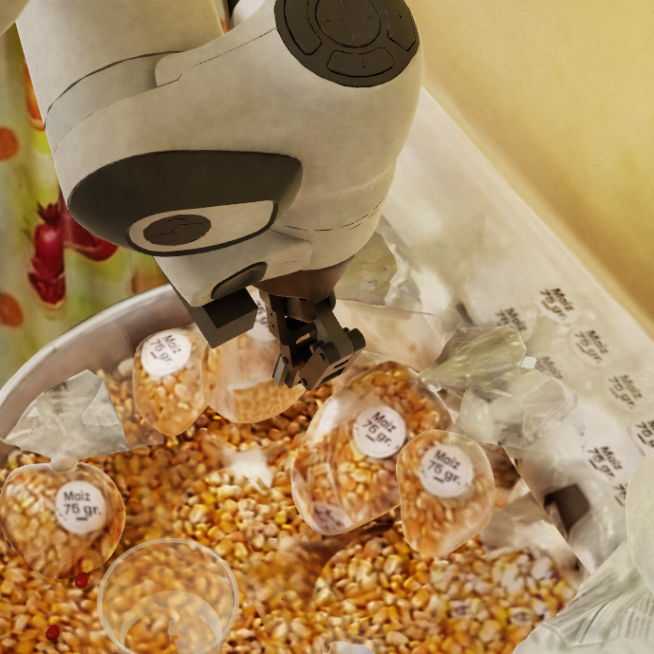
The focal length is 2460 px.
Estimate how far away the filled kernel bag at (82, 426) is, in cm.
140.4
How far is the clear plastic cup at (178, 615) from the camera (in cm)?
141.1
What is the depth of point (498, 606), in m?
1.43
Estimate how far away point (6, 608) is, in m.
1.38
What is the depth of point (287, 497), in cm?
146.4
